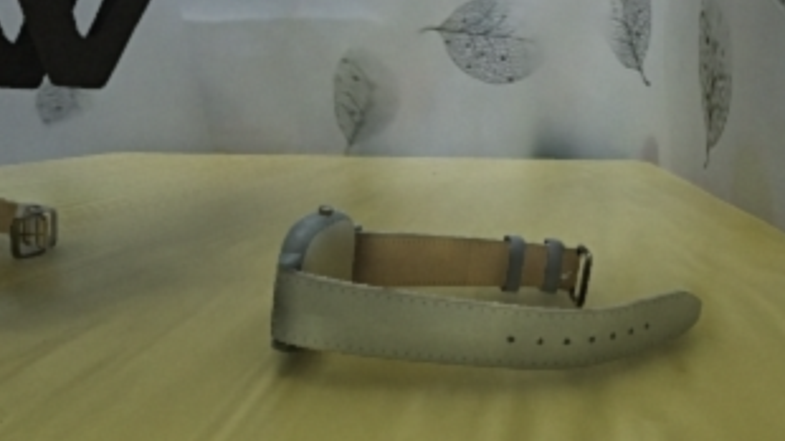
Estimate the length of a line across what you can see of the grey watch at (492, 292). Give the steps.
Real size ≈ 10.5 cm
Edge pixels: (276, 277), (701, 307)
Size in pixels = √((701 - 276)² + (307 - 277)²) = 426 px
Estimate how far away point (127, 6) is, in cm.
19.1
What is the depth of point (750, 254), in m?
0.256
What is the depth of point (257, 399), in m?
0.129
